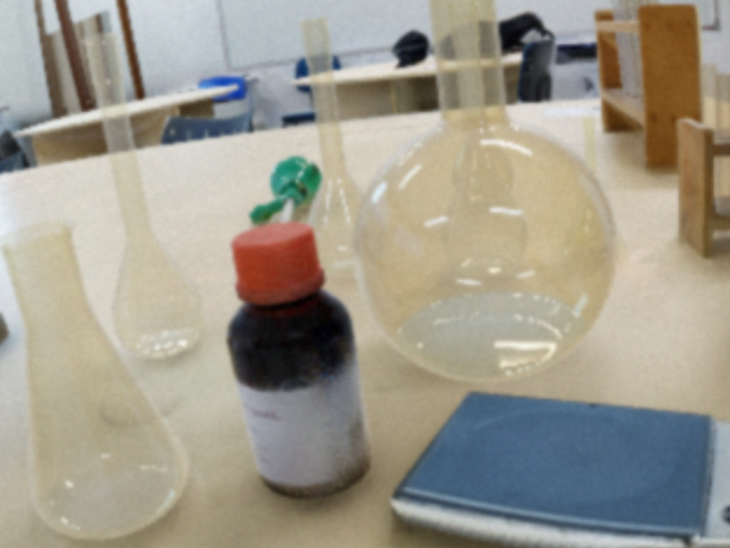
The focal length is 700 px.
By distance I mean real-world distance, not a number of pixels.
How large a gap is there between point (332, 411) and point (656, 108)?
527mm

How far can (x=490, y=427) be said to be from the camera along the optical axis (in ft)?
0.84

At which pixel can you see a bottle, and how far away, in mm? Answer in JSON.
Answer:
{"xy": [316, 406], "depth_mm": 238}

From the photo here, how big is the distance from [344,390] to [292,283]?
4.3 cm

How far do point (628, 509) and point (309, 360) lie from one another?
115mm

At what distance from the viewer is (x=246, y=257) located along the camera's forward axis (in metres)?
0.23

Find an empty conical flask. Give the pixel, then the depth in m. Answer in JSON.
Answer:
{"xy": [113, 467], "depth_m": 0.231}

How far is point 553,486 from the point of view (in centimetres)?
21.7

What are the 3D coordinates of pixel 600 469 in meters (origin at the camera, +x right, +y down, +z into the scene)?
(0.079, 0.066, 0.221)

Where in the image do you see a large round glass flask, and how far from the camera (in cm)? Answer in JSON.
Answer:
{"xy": [434, 260], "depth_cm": 28.2}

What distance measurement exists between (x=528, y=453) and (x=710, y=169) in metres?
0.27

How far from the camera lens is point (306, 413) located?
0.780 feet

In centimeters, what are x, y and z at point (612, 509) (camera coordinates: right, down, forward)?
(7.7, 7.3, 20.1)

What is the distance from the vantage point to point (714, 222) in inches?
16.46

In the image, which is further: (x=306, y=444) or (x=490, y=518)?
(x=306, y=444)

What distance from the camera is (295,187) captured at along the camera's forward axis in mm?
653

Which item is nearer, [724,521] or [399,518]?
[724,521]

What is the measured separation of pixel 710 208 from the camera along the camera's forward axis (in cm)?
41.5

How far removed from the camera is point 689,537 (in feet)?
0.60

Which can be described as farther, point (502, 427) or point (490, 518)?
point (502, 427)
